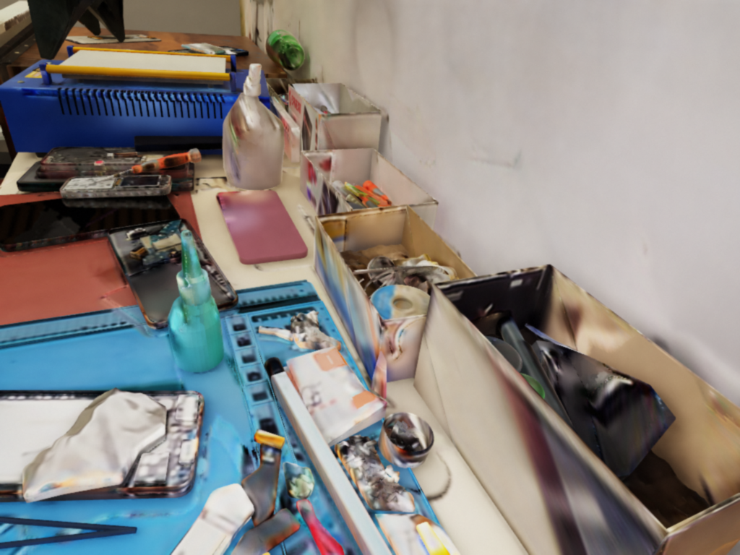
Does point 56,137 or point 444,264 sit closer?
point 444,264

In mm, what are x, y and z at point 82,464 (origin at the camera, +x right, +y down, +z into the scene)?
(-157, 102, 273)

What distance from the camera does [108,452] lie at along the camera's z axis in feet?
0.927

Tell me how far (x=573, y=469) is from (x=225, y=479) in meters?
0.191

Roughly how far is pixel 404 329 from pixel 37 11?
39.8 centimetres

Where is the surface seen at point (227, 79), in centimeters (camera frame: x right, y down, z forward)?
(-19.0, -26.4, 67.0)

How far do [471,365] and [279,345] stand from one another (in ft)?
0.534

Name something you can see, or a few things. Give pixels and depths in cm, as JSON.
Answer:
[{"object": "pinkish-mauve phone", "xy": [274, 237], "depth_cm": 52.4}, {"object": "crumpled white sheet", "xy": [101, 433], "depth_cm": 28.9}, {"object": "long grey bar", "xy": [295, 412], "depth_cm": 32.0}]

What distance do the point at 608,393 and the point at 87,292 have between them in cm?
41.1

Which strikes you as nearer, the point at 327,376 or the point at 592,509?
the point at 592,509

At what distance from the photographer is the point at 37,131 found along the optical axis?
25.08 inches

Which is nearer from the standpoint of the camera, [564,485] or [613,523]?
[613,523]

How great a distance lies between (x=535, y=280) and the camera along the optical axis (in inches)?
14.26

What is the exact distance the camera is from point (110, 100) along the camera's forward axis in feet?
2.082

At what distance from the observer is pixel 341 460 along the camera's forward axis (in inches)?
12.15

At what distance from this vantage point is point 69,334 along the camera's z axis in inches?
15.05

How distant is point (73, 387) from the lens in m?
0.339

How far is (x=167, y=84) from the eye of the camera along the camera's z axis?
684mm
